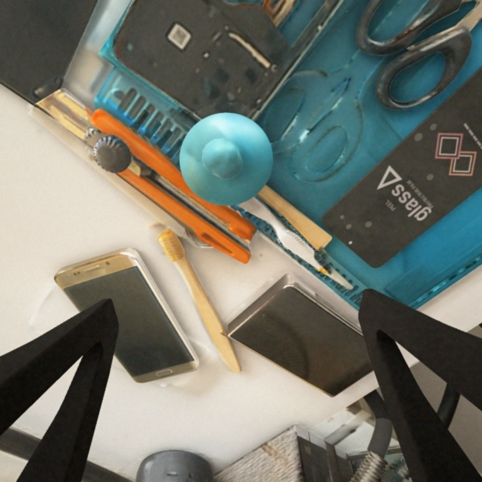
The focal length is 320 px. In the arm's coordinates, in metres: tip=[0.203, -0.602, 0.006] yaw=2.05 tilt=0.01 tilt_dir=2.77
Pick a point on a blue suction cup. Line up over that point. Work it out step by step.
Blue suction cup: pixel (234, 176)
Where the gripper would land: (233, 203)
Error right in the picture ≈ 0.001 m
Error up in the picture ≈ 0.020 m
Picture right, in the arm's axes = (cos(yaw), sin(yaw)) = (cos(2.05), sin(2.05)) = (-0.461, 0.887)
Picture up, in the arm's axes = (-sin(yaw), cos(yaw)) = (-0.887, -0.461)
Move = error right × picture right + error up × picture up = 0.001 × (-0.461, 0.887) + 0.020 × (-0.887, -0.461) = (-0.018, -0.008) m
Target = tip + move = (0.203, -0.602) + (-0.018, -0.008) = (0.185, -0.610) m
Length of the move = √((-0.018)² + (-0.008)²) = 0.01970 m
Lined up already (within 0.02 m)? 0.01970 < 0.02, so yes
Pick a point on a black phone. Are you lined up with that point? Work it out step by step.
Black phone: pixel (300, 332)
Where the gripper would land: (233, 203)
Error right in the picture ≈ 0.055 m
Error up in the picture ≈ -0.128 m
Picture right, in the arm's axes = (cos(yaw), sin(yaw)) = (cos(2.05), sin(2.05)) = (-0.461, 0.887)
Picture up, in the arm's axes = (-sin(yaw), cos(yaw)) = (-0.887, -0.461)
Move = error right × picture right + error up × picture up = 0.055 × (-0.461, 0.887) + (-0.128) × (-0.887, -0.461) = (0.088, 0.108) m
Target = tip + move = (0.203, -0.602) + (0.088, 0.108) = (0.291, -0.494) m
Length of the move = √(0.088² + 0.108²) = 0.139 m
Lined up (within 0.02 m)? 0.139 ≥ 0.02, so no
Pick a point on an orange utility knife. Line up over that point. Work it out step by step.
Orange utility knife: pixel (187, 209)
Where the gripper would land: (233, 203)
Error right in the picture ≈ -0.031 m
Error up in the picture ≈ -0.011 m
Picture right, in the arm's axes = (cos(yaw), sin(yaw)) = (cos(2.05), sin(2.05)) = (-0.461, 0.887)
Picture up, in the arm's axes = (-sin(yaw), cos(yaw)) = (-0.887, -0.461)
Move = error right × picture right + error up × picture up = -0.031 × (-0.461, 0.887) + (-0.011) × (-0.887, -0.461) = (0.024, -0.022) m
Target = tip + move = (0.203, -0.602) + (0.024, -0.022) = (0.227, -0.624) m
Length of the move = √(0.024² + (-0.022)²) = 0.033 m
Lined up already (within 0.02 m)? 0.033 ≥ 0.02, so no
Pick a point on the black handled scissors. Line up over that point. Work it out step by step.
Black handled scissors: pixel (449, 40)
Where the gripper would land: (233, 203)
Error right in the picture ≈ 0.123 m
Error up in the picture ≈ 0.086 m
Picture right, in the arm's axes = (cos(yaw), sin(yaw)) = (cos(2.05), sin(2.05)) = (-0.461, 0.887)
Picture up, in the arm's axes = (-sin(yaw), cos(yaw)) = (-0.887, -0.461)
Move = error right × picture right + error up × picture up = 0.123 × (-0.461, 0.887) + 0.086 × (-0.887, -0.461) = (-0.133, 0.069) m
Target = tip + move = (0.203, -0.602) + (-0.133, 0.069) = (0.070, -0.533) m
Length of the move = √((-0.133)² + 0.069²) = 0.150 m
Lined up already (within 0.02 m)? 0.150 ≥ 0.02, so no
